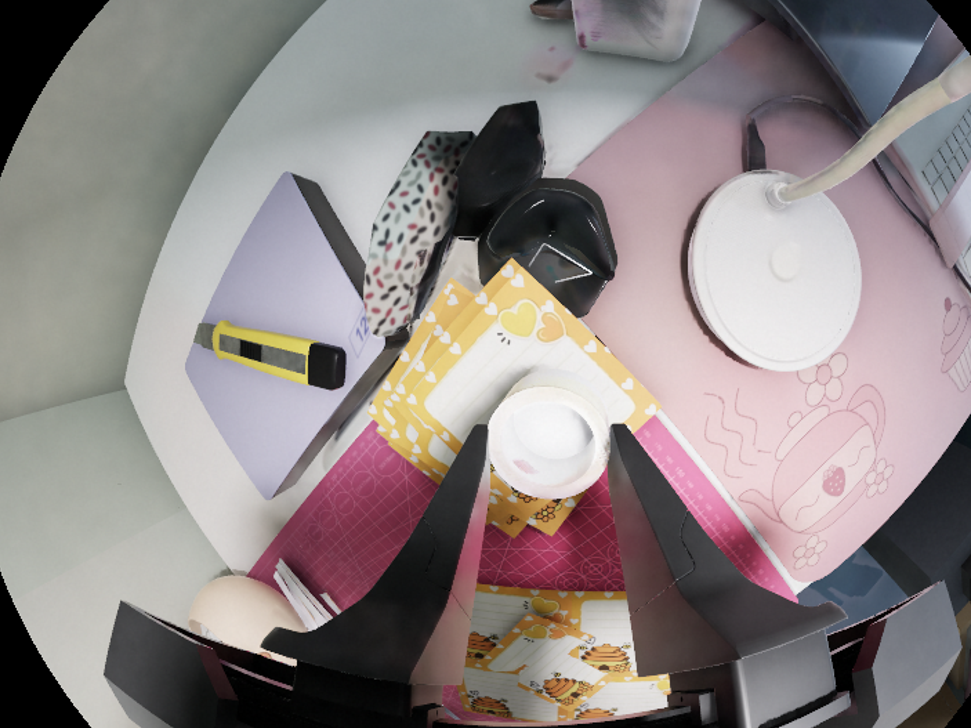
**Question:** How far away from the fingertips is the white desk lamp seen at <761, 288>? Roughly is fine.
**Answer:** roughly 12 cm

**Question:** Which way, and how far, should the hand shift sideways to be centered on the black cable seen at <757, 148>? Roughly is fine.
**Answer:** 11 cm to the right

**Question:** how far ahead along the gripper direction is the black cable seen at <757, 148>
Roughly is fine.
**Answer:** roughly 11 cm

